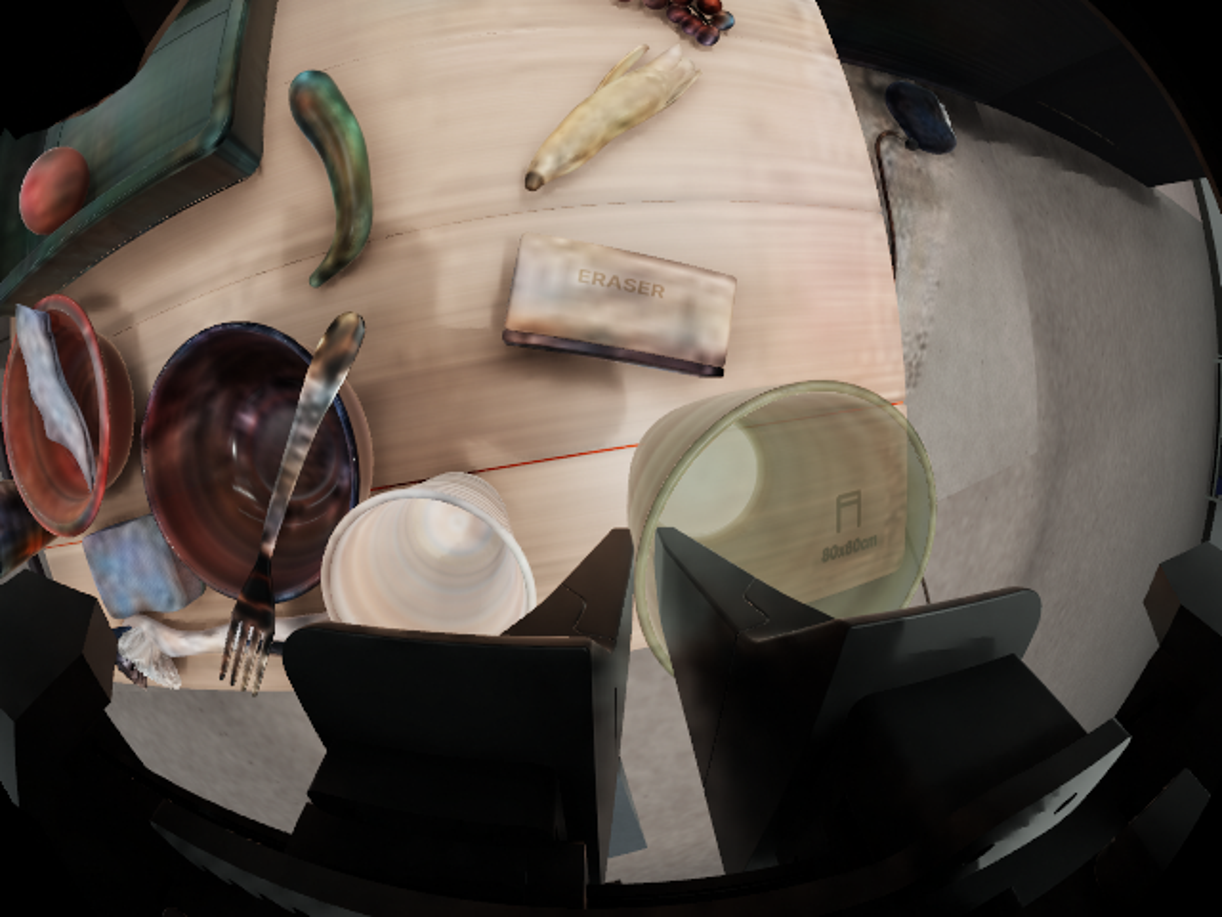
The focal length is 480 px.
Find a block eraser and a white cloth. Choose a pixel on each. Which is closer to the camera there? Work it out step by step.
Block eraser: at (671, 310), depth ≈ 24.2 cm
White cloth: at (73, 426), depth ≈ 17.9 cm
Depths: 17.9 < 24.2
Answer: white cloth
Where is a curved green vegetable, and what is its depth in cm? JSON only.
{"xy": [333, 136], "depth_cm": 19.7}
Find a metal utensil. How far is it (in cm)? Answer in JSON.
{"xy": [321, 379], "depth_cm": 17.8}
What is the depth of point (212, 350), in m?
0.182
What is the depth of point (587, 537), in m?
0.292
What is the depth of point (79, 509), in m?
0.173
